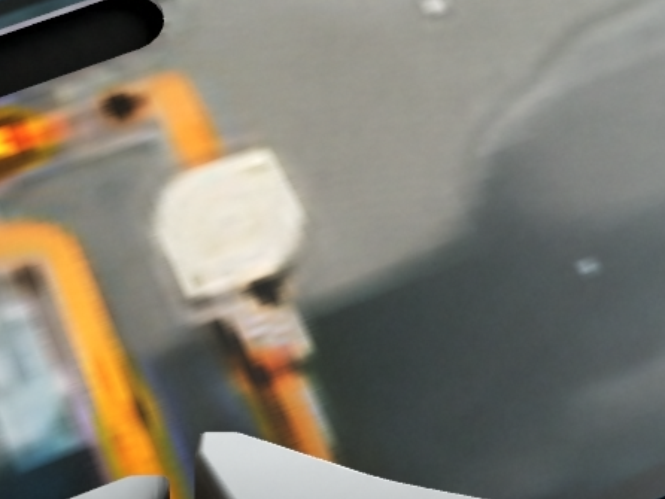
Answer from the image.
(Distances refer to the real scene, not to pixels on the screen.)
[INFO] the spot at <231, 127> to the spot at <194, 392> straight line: 2.6 centimetres
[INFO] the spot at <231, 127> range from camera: 14.2 centimetres
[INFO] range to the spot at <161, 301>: 13.3 centimetres
